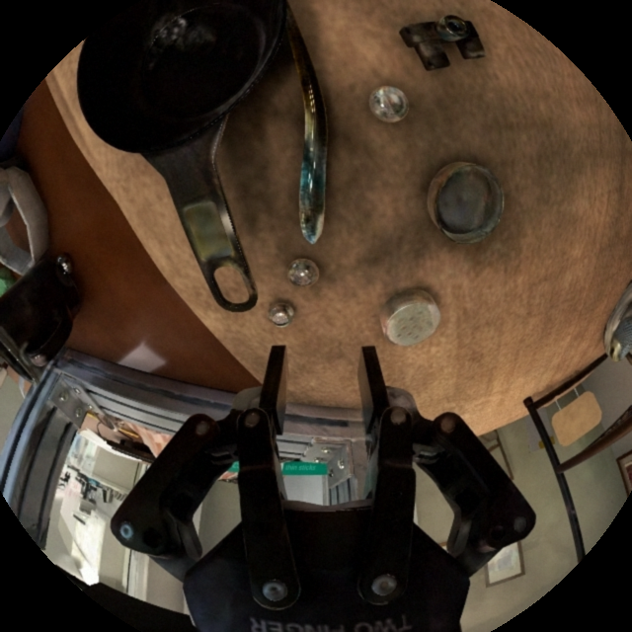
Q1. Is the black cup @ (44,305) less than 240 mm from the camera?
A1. Yes.

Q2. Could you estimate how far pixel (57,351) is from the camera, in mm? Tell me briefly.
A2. Depth: 103 mm.

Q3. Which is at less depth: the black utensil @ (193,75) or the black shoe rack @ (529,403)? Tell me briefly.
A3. Looks like the black utensil.

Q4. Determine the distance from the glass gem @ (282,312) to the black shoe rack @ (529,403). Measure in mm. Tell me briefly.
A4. The distance is about 420 mm.

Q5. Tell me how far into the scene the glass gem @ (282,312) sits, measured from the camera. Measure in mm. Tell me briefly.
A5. Depth: 156 mm.

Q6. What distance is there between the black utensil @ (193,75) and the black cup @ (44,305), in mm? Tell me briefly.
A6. Roughly 187 mm.

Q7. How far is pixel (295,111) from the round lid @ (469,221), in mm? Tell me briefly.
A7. Estimated: 109 mm.

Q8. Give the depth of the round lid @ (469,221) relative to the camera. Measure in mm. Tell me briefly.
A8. Depth: 116 mm.

